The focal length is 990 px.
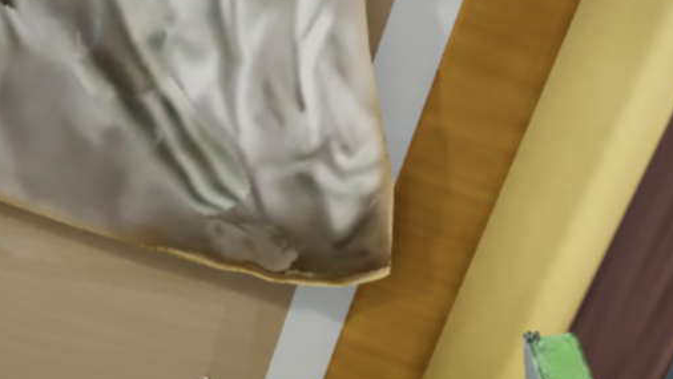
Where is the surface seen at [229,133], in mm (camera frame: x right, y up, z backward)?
(-30, 16, -280)

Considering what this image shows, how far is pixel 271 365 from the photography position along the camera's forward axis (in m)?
0.341

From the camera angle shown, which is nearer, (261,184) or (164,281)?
(261,184)

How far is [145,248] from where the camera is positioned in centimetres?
32.1

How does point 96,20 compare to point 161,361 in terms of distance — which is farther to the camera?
point 161,361

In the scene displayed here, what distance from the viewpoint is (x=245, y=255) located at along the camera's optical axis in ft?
1.005

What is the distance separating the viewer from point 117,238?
1.007ft

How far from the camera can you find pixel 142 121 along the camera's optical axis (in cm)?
28.3

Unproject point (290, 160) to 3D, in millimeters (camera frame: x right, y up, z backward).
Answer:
(-13, 8, -277)

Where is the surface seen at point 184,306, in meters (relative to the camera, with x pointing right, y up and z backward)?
(-0.050, -0.039, -0.331)

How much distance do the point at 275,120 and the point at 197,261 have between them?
58mm

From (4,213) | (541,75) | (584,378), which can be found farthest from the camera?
(4,213)

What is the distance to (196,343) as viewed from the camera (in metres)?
0.337

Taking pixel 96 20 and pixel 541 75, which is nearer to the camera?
pixel 96 20

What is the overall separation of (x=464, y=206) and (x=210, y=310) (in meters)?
0.092

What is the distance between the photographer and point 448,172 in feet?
1.002

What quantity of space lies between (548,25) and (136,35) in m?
0.116

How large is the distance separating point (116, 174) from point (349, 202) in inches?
2.68

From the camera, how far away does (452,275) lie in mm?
319

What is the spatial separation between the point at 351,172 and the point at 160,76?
6.0 centimetres

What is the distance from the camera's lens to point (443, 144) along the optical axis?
11.90 inches

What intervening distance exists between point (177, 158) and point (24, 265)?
7.5cm

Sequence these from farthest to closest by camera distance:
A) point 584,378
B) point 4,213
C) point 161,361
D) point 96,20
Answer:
point 161,361 → point 4,213 → point 96,20 → point 584,378
